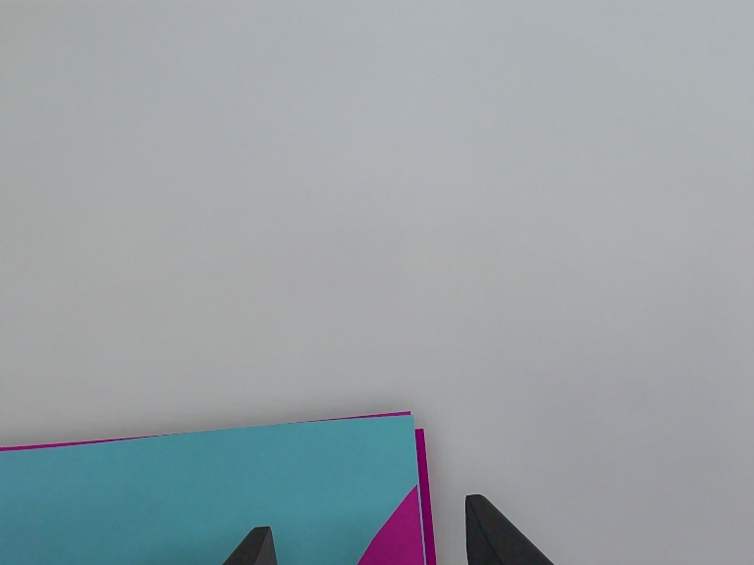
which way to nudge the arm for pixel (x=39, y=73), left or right Left.
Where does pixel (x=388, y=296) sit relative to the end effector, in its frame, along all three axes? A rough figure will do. 1 centimetre right, 1 centimetre up, 8 centimetres forward.
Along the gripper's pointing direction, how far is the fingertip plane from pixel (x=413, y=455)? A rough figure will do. 3 centimetres.
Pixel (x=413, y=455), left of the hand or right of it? Right.
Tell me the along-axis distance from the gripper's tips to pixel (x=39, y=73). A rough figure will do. 18 centimetres.
